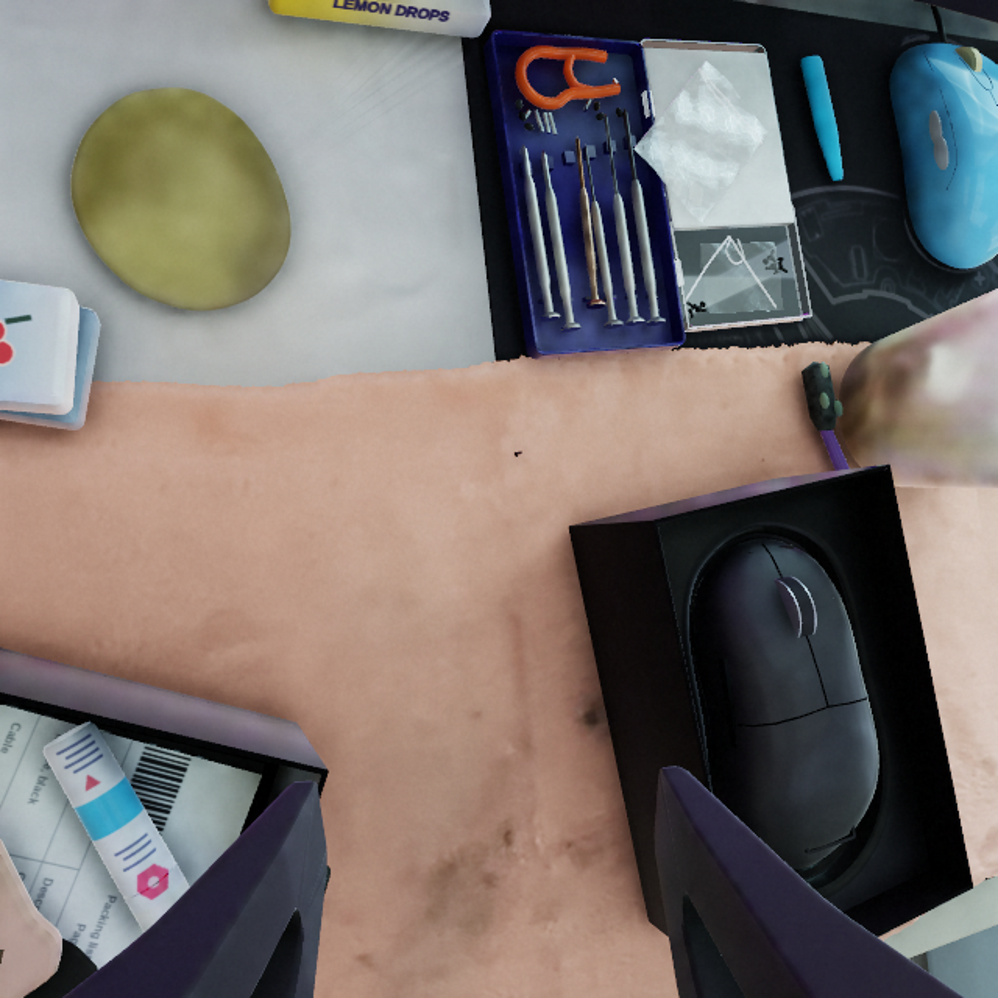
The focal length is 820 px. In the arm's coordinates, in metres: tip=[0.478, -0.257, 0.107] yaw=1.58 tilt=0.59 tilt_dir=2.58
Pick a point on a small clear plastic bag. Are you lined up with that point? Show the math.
Small clear plastic bag: pixel (685, 141)
Going straight down, the gripper lands at: (294, 644)
Gap right in the picture ≈ 0.169 m
Gap up in the picture ≈ 0.208 m
Picture right, in the arm's axes = (cos(yaw), sin(yaw)) = (cos(1.58), sin(1.58)) = (-0.009, 1.000)
Picture up, in the arm's axes = (-sin(yaw), cos(yaw)) = (-1.000, -0.009)
Move = gap right · picture right + gap up · picture up = 0.169 · (-0.009, 1.000) + 0.208 · (-1.000, -0.009) = (-0.210, 0.167) m
Target = tip + move = (0.478, -0.257) + (-0.210, 0.167) = (0.268, -0.090) m
Distance to move = √((-0.210)² + 0.167²) = 0.268 m
Lined up (within 0.02 m)? 0.268 ≥ 0.02, so no
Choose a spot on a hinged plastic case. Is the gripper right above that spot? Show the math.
Hinged plastic case: pixel (730, 289)
Going straight down, the gripper lands at: (294, 644)
Gap right in the picture ≈ 0.194 m
Gap up in the picture ≈ 0.146 m
Picture right, in the arm's axes = (cos(yaw), sin(yaw)) = (cos(1.58), sin(1.58)) = (-0.009, 1.000)
Picture up, in the arm's axes = (-sin(yaw), cos(yaw)) = (-1.000, -0.009)
Move = gap right · picture right + gap up · picture up = 0.194 · (-0.009, 1.000) + 0.146 · (-1.000, -0.009) = (-0.148, 0.193) m
Target = tip + move = (0.478, -0.257) + (-0.148, 0.193) = (0.330, -0.064) m
Distance to move = √((-0.148)² + 0.193²) = 0.243 m
Lined up (within 0.02 m)? 0.243 ≥ 0.02, so no
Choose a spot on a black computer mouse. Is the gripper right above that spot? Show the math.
Black computer mouse: pixel (760, 688)
Going straight down, the gripper lands at: (294, 644)
Gap right in the picture ≈ 0.153 m
Gap up in the picture ≈ -0.019 m
Picture right, in the arm's axes = (cos(yaw), sin(yaw)) = (cos(1.58), sin(1.58)) = (-0.009, 1.000)
Picture up, in the arm's axes = (-sin(yaw), cos(yaw)) = (-1.000, -0.009)
Move = gap right · picture right + gap up · picture up = 0.153 · (-0.009, 1.000) + (-0.019) · (-1.000, -0.009) = (0.018, 0.153) m
Target = tip + move = (0.478, -0.257) + (0.018, 0.153) = (0.496, -0.104) m
Distance to move = √(0.018² + 0.153²) = 0.154 m
Lined up (within 0.02 m)? 0.154 ≥ 0.02, so no
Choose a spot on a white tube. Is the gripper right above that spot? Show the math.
White tube: pixel (83, 783)
Going straight down, the gripper lands at: (294, 644)
Gap right in the picture ≈ -0.065 m
Gap up in the picture ≈ -0.030 m
Picture right, in the arm's axes = (cos(yaw), sin(yaw)) = (cos(1.58), sin(1.58)) = (-0.009, 1.000)
Picture up, in the arm's axes = (-sin(yaw), cos(yaw)) = (-1.000, -0.009)
Move = gap right · picture right + gap up · picture up = -0.065 · (-0.009, 1.000) + (-0.030) · (-1.000, -0.009) = (0.031, -0.065) m
Target = tip + move = (0.478, -0.257) + (0.031, -0.065) = (0.509, -0.322) m
Distance to move = √(0.031² + (-0.065)²) = 0.072 m
Lined up (within 0.02 m)? 0.072 ≥ 0.02, so no
